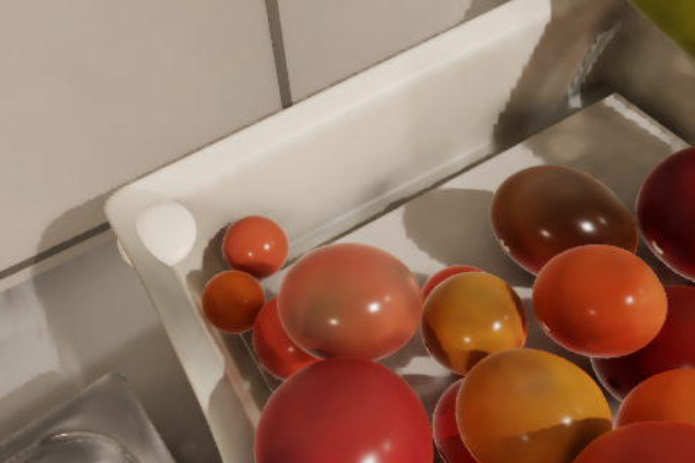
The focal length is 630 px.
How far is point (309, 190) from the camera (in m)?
0.437
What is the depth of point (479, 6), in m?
0.487
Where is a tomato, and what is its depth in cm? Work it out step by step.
Position in the image: (620, 304)
Opposite edges: (599, 244), (599, 357)
Span in the image = 357 − 244 = 113 px
Real span ≈ 5.3 cm
Distance = focal length × real span ÷ span in the image = 630 × 5.3 ÷ 113 = 29.5 cm
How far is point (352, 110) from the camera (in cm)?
40.4
